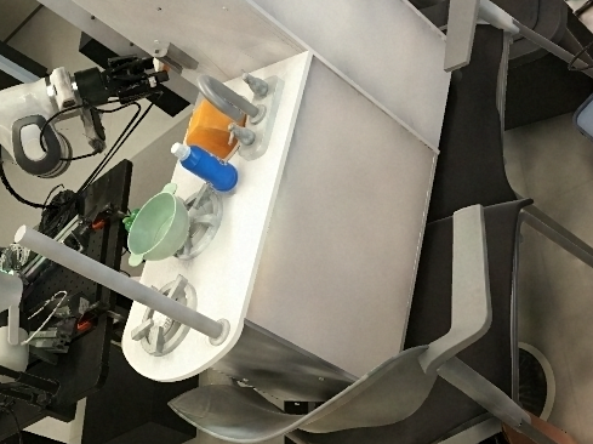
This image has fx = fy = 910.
What's the length of the vector from the light green bowl at [171, 229] to the blue bottle at [221, 178], in m? Digits only.
0.12
What's the range from the camera to the light green bowl at [171, 229], in m? Digits only.
1.45
depth check: the tap spout at [214, 89] beyond the spot at pixel [531, 217]? True or false?
false
how far is it the tap spout at [214, 89] to the spot at pixel [355, 404]
(in m) Digits only.
0.54
